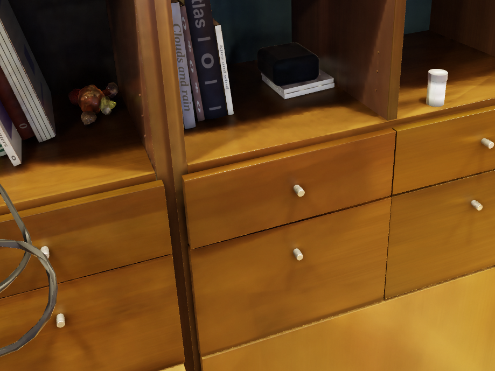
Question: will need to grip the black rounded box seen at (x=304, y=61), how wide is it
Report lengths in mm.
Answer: 119mm

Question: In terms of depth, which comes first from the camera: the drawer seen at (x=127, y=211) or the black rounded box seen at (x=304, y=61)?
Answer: the drawer

